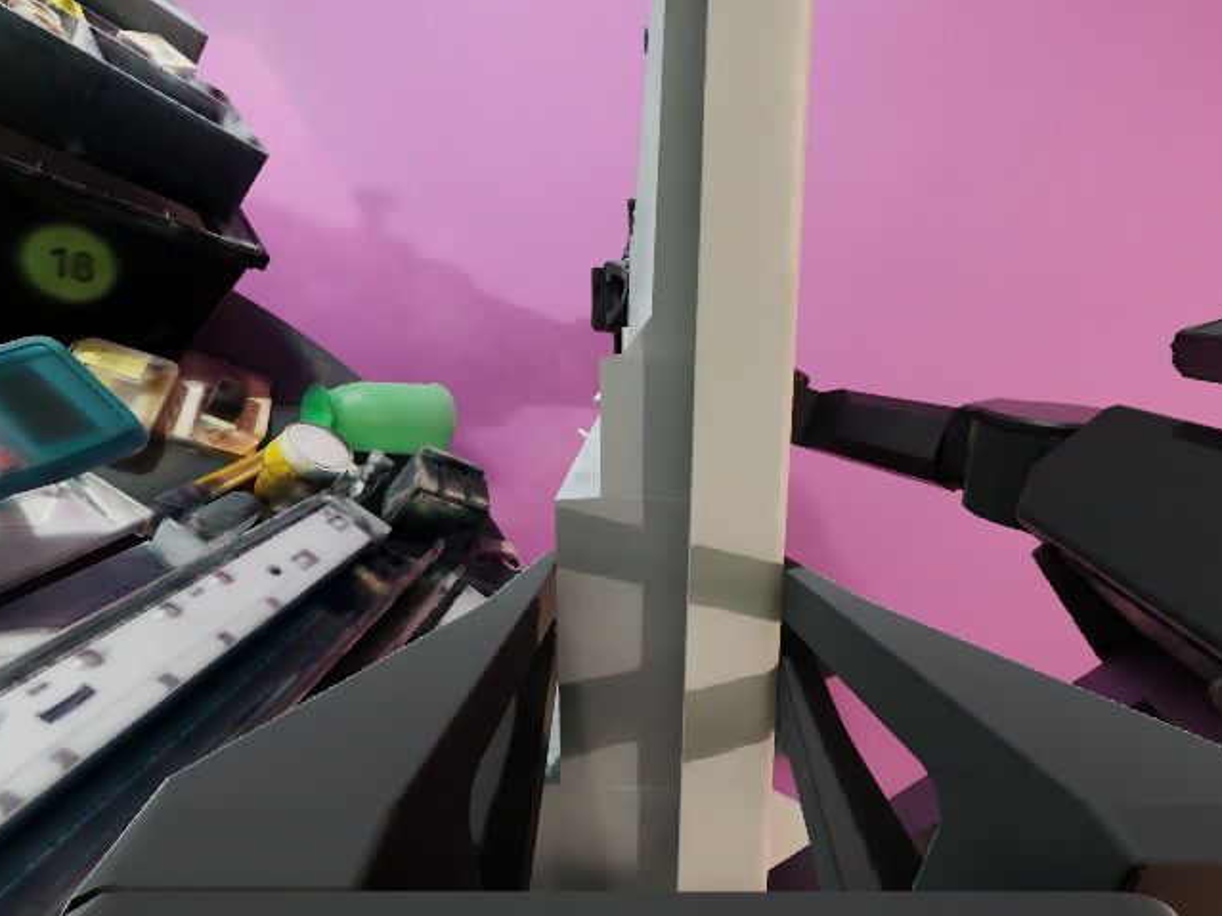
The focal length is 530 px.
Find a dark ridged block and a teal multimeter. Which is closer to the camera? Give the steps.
Dark ridged block: at (444, 503), depth: about 47.2 cm
Teal multimeter: at (54, 427), depth: about 25.4 cm
Comparison: 25.4 < 47.2
Closer: teal multimeter
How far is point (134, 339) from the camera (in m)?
0.447
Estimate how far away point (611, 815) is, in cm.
10.7
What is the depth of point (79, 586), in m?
0.293
